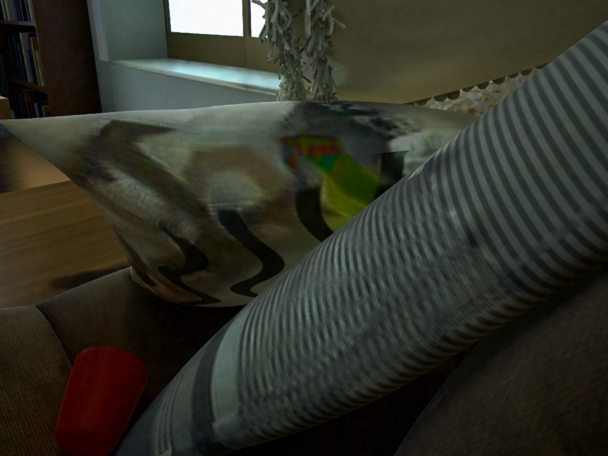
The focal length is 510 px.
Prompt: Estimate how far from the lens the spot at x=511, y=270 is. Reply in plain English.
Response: The distance between the lens and the spot at x=511, y=270 is 254 millimetres.

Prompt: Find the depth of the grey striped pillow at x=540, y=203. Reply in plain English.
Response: The range from the camera to the grey striped pillow at x=540, y=203 is 249 millimetres.

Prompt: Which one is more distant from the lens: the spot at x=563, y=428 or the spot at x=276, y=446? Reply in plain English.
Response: As for the spot at x=563, y=428 and the spot at x=276, y=446, the farther away is the spot at x=276, y=446.

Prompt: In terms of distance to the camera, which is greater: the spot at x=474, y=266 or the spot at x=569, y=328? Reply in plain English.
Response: When the spot at x=474, y=266 and the spot at x=569, y=328 are compared by camera distance, the farther is the spot at x=474, y=266.

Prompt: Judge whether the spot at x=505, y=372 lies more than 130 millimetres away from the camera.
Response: yes

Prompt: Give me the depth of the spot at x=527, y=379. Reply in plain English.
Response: The spot at x=527, y=379 appears at a camera distance of 219 millimetres.

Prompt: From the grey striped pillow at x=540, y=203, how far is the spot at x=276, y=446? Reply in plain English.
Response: The distance from the grey striped pillow at x=540, y=203 to the spot at x=276, y=446 is 341 millimetres.

